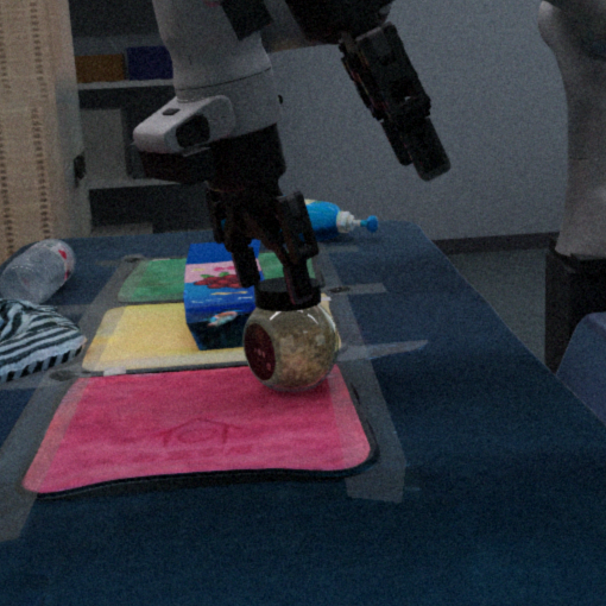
the pink mat at pixel x=208, y=444 depth: 84.0 cm
nearer the camera, the glass jar at pixel x=303, y=349 or the clear plastic water bottle at pixel x=54, y=266: the glass jar
far object the spot at x=483, y=317 vs the spot at x=156, y=523: the spot at x=483, y=317
farther from viewpoint the spot at x=75, y=328 vs the spot at x=528, y=599: the spot at x=75, y=328
